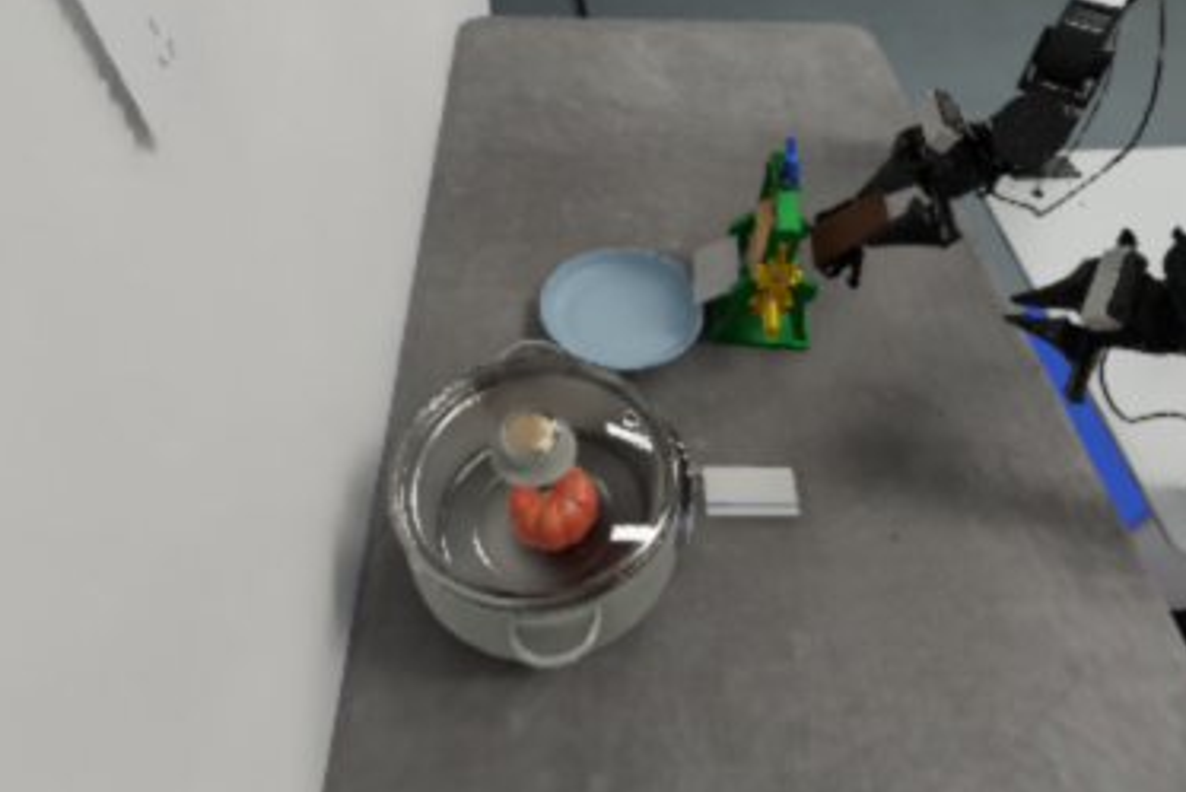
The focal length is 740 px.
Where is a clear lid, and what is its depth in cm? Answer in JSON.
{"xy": [548, 440], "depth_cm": 57.1}
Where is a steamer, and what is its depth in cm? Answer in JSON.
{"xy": [538, 637], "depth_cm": 58.3}
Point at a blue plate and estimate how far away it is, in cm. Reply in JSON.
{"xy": [589, 316], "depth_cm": 90.5}
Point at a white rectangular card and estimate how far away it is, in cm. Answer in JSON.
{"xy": [761, 491], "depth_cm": 76.8}
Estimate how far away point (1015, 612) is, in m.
0.71
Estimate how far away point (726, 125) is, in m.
1.18
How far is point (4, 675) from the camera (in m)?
0.27
